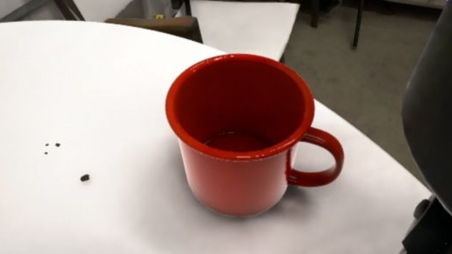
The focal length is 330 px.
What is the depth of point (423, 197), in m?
0.234
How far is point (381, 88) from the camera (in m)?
1.329
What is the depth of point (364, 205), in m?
0.233
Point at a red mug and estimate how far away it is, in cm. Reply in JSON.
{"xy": [214, 128], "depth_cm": 28.0}
